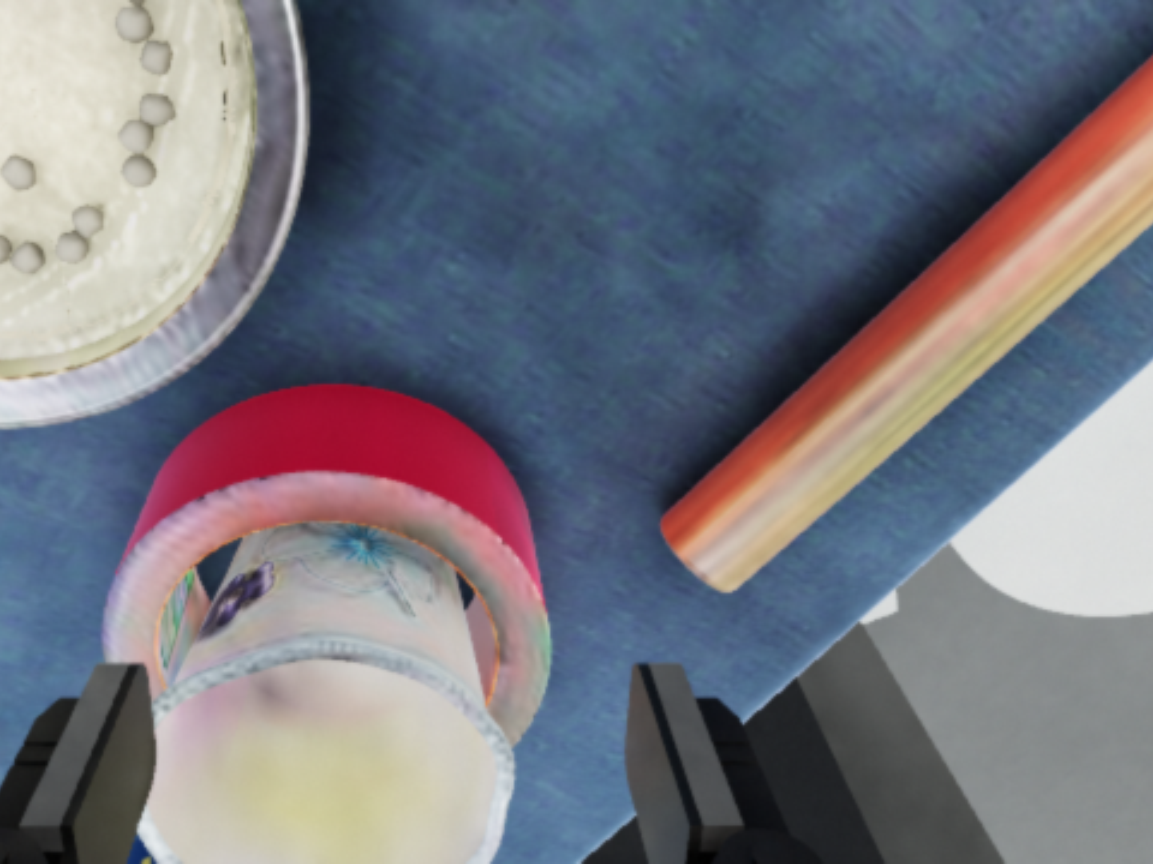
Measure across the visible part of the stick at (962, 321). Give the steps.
Physical size ≈ 2.5 cm
Edges: (919, 276), (998, 359)
Size in pixels = √((998 − 919)² + (359 − 276)²) = 115 px
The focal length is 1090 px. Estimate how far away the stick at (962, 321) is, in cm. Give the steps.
Depth = focal length × physical size ÷ size in pixels = 1090 × 2.5 ÷ 115 = 23.7 cm
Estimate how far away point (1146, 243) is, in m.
0.25
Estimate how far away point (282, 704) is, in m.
0.27
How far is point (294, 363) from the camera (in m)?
0.26
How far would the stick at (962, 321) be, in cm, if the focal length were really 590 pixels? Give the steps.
Depth = focal length × physical size ÷ size in pixels = 590 × 2.5 ÷ 115 = 12.8 cm
